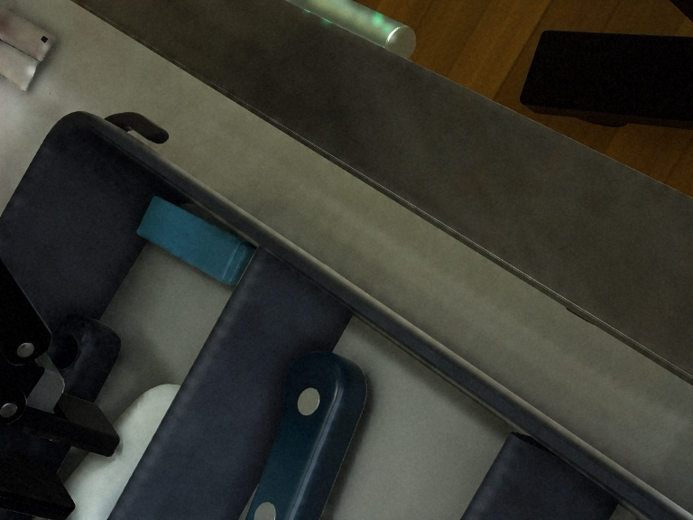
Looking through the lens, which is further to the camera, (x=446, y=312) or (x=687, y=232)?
(x=446, y=312)

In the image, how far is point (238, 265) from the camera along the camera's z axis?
40.5 centimetres

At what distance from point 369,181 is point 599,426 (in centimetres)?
16.1

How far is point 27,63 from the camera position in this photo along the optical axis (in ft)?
1.85

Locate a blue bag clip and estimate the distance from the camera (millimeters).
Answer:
(174, 226), 432 millimeters

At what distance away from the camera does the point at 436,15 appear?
1384 millimetres

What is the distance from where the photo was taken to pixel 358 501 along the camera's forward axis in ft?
1.17

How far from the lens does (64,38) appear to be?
0.56 metres

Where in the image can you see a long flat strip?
[13, 71]

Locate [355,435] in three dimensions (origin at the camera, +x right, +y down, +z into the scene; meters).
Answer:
(0.002, 0.049, 0.366)

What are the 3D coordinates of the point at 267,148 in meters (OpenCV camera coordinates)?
(-0.027, -0.038, 0.450)

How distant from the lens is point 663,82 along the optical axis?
1.04 metres

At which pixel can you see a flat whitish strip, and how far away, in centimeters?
[14, 34], 58.1 centimeters

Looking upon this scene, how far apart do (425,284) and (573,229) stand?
22.1cm

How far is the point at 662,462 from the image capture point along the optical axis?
1.036 feet

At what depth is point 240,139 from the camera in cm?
46.1

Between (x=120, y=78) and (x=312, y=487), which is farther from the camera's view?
(x=120, y=78)

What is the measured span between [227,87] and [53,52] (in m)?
0.36

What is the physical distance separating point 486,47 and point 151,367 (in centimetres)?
94.4

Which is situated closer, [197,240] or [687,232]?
[687,232]
